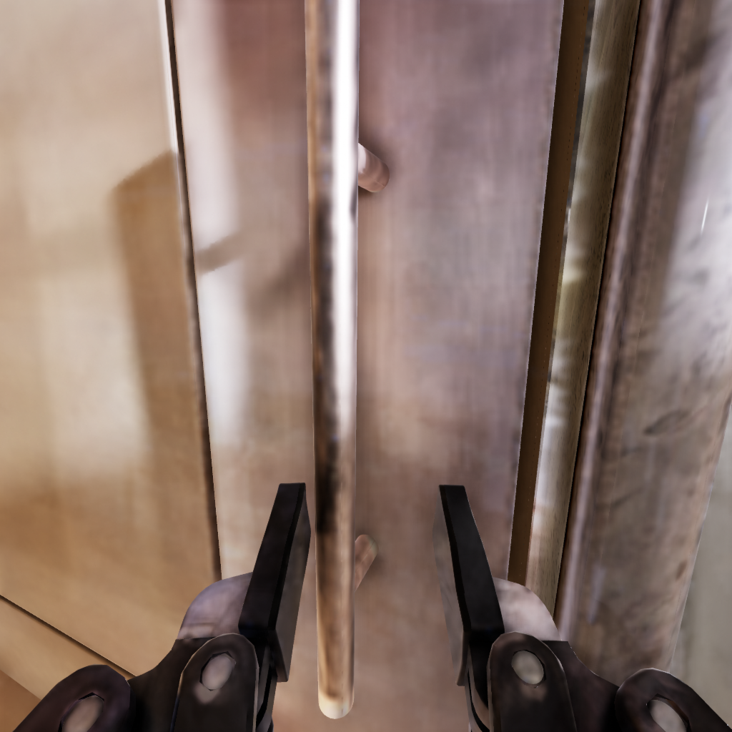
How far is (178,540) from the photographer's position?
0.609 ft

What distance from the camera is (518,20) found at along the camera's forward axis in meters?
0.092

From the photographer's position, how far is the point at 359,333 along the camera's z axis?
125 mm

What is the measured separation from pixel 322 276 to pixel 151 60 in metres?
0.122

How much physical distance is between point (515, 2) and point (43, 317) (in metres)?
0.236

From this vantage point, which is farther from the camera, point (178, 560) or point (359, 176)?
point (178, 560)

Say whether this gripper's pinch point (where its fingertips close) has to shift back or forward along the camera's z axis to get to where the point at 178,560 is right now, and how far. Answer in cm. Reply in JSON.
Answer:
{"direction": "forward", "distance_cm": 8.1}

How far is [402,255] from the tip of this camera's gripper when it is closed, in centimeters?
7.5

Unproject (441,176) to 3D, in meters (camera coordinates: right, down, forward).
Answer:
(0.021, -0.053, 0.106)

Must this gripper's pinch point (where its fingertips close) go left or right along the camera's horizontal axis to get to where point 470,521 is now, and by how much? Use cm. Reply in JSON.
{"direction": "right", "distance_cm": 2.4}

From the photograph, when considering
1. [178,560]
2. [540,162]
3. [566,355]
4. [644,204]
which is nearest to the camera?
[644,204]

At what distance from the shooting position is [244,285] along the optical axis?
0.141 metres

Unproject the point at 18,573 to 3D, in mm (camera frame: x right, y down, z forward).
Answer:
(-244, 146, 266)

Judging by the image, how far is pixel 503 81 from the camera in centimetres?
9.6

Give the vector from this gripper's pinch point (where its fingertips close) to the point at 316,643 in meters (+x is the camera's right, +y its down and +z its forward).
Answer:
(-0.022, 0.078, 0.054)

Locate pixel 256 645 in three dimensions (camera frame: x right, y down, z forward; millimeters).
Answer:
(-20, 51, 70)

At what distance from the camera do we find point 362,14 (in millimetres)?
106

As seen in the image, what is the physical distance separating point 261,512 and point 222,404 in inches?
1.92

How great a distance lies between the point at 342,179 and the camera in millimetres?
86

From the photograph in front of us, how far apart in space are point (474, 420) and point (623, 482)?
0.047 metres

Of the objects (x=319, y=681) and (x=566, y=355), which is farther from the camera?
(x=566, y=355)

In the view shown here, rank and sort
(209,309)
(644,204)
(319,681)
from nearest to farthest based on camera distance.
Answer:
(644,204), (319,681), (209,309)

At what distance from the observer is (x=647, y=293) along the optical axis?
0.065 m

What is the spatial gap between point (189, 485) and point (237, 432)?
43mm

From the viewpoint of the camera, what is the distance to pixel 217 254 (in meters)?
0.143

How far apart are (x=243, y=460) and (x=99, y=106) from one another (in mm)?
155
